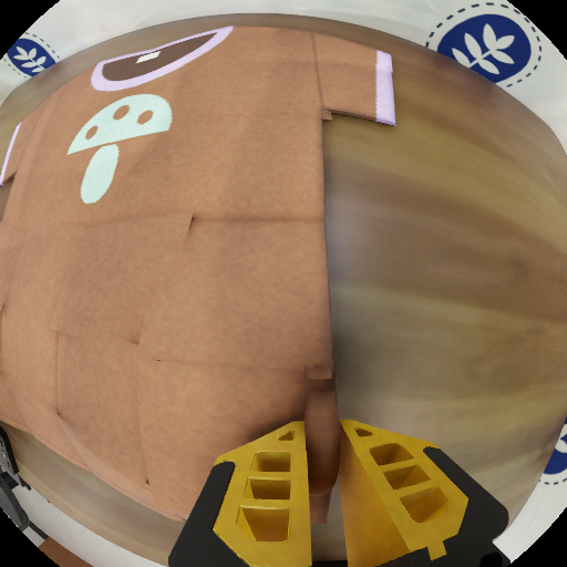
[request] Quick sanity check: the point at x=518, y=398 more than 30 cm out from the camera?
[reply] no
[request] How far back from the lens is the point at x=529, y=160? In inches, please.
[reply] Close to 5.7 in.
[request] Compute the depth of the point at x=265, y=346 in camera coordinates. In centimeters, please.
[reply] Roughly 9.5 cm from the viewpoint.
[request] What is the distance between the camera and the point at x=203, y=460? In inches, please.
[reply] Maybe 3.2 in.
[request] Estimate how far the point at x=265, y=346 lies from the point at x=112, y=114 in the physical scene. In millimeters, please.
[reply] They're about 216 mm apart.
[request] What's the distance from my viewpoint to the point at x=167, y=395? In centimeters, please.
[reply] 8.8 cm.
